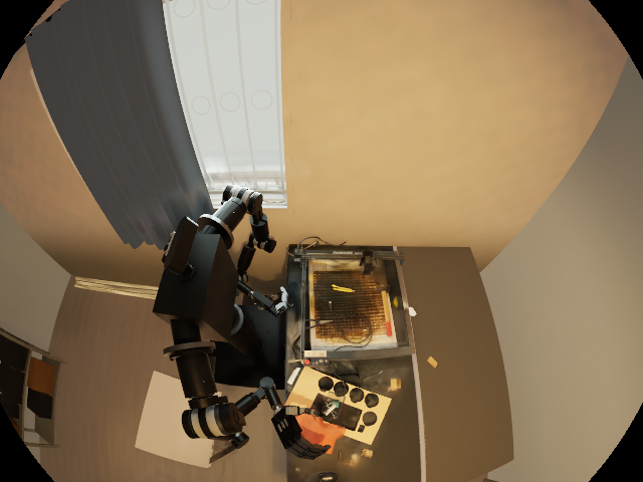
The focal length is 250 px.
Operator: is the tan board at column 342, row 397 behind the brown woven mat at column 341, row 273 depth-wise
Yes or no?
Robot: no
Operator: is the wooden board at column 308, row 380 behind the point at column 327, row 295 depth-wise
Yes or no?
Robot: no
Operator: is the point at column 309, row 292 behind the point at column 187, row 381 depth-wise
Yes or no?
Robot: yes
Operator: is the point at column 197, row 273 behind the point at column 266, row 331 depth-wise
Yes or no?
Robot: no
Operator: Quick one: depth of the point at column 314, row 312?
Robot: The point at column 314, row 312 sits about 1.24 m away.
Operator: Estimate the distance between the camera and the point at column 200, row 450.
Robot: 1.21 m, roughly.
